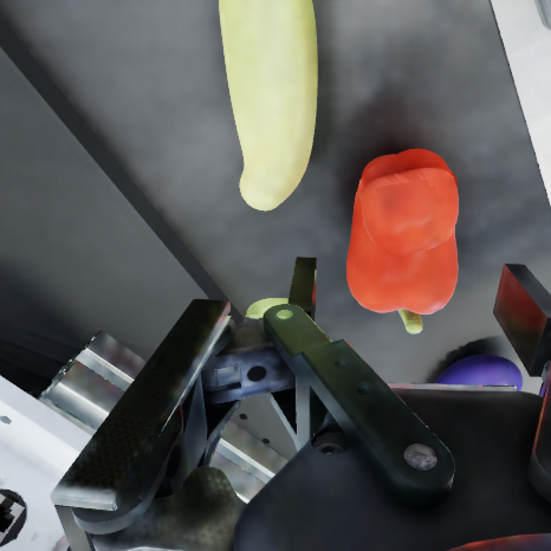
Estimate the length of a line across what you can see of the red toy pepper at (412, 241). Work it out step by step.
Real size ≈ 4.1 cm
Opposite edges: (349, 241), (456, 241)
Size in the image = 456 - 349 = 107 px
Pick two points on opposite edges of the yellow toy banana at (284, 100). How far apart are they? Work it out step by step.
Real size ≈ 3.0 cm
Opposite edges: (231, 106), (316, 98)
Size in the image = √((316 - 231)² + (106 - 98)²) = 85 px
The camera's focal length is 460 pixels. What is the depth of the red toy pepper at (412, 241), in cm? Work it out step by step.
Distance = focal length × real size / size in the image = 460 × 4.1 / 107 = 17.6 cm
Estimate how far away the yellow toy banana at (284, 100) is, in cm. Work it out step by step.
Distance = focal length × real size / size in the image = 460 × 3.0 / 85 = 16.2 cm
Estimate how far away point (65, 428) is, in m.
0.209
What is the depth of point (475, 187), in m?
0.197
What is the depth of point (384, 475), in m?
0.076
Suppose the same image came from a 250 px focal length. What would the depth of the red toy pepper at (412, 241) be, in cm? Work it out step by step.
Distance = focal length × real size / size in the image = 250 × 4.1 / 107 = 9.6 cm
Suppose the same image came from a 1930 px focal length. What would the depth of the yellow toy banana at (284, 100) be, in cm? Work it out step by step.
Distance = focal length × real size / size in the image = 1930 × 3.0 / 85 = 68.1 cm
